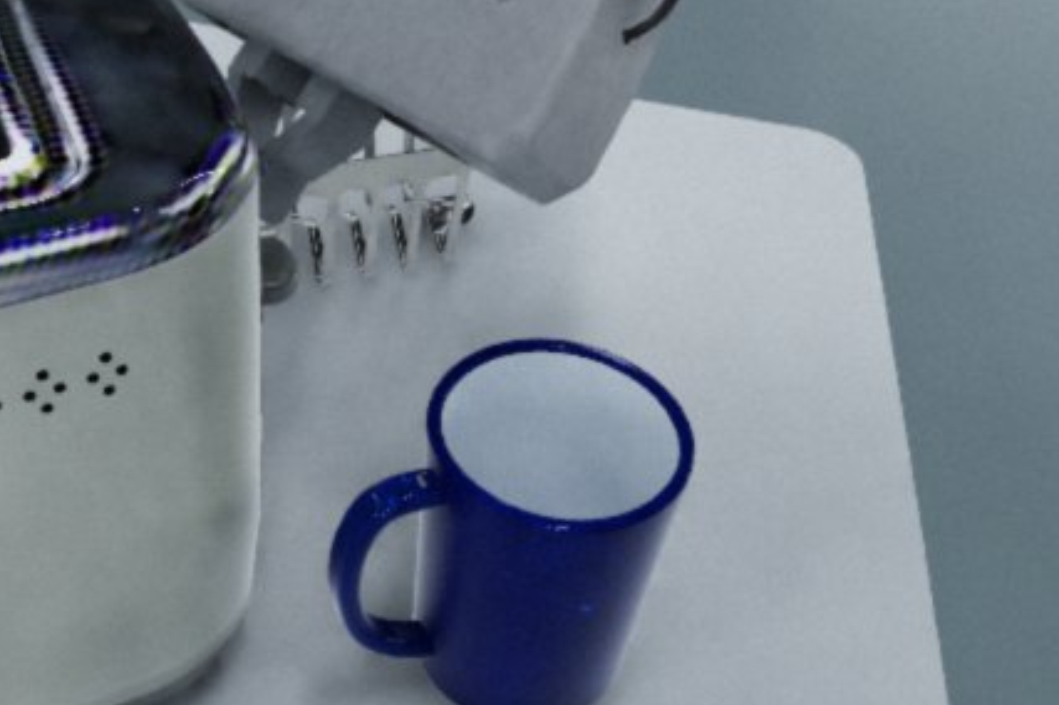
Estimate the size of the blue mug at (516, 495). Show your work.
Actual size ≈ 11.4 cm
Opposite edges: (442, 694), (574, 342)
Apparent size = √((574 - 442)² + (694 - 342)²) = 376 px
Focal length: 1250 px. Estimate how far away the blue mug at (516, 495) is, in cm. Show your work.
Distance = focal length · actual size / apparent size = 1250 · 11.4 / 376 = 37.9 cm
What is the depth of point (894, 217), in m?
1.832
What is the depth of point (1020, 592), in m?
1.296
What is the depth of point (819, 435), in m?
0.490
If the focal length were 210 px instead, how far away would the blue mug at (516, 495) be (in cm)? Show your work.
Distance = focal length · actual size / apparent size = 210 · 11.4 / 376 = 6.4 cm
